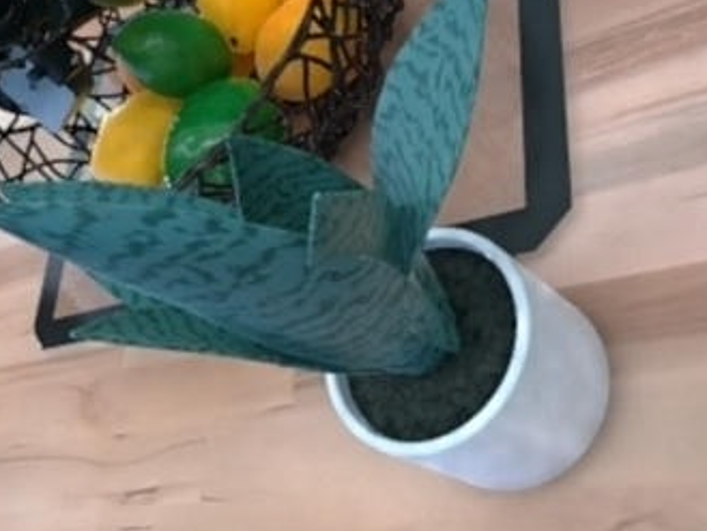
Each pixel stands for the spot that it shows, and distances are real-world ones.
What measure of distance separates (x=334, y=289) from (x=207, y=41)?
12.12 inches

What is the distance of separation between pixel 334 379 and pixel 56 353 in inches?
13.28

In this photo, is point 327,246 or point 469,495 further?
point 469,495

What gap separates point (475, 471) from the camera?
0.351 metres

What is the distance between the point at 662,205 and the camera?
0.393m

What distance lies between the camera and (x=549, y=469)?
0.366 meters

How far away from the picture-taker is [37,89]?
1.479 ft

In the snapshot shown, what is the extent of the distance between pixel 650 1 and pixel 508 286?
0.188 m

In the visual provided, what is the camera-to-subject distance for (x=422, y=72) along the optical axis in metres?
0.250

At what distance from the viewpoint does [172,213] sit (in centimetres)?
18.8

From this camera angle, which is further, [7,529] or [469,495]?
[7,529]

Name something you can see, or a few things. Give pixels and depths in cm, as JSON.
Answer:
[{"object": "dark green fruit", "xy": [162, 67], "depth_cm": 49.6}, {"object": "green plant", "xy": [454, 317], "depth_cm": 34.5}]

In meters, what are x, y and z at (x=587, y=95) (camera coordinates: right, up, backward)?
(0.114, 0.084, -0.436)

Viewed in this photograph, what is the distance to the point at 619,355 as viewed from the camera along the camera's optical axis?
380 mm

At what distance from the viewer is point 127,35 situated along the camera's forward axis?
49.7 centimetres

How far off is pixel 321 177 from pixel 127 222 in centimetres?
11.3

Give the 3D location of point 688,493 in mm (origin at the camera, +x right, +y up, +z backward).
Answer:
(127, -87, -346)

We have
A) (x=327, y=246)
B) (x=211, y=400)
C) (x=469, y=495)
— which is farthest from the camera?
(x=211, y=400)
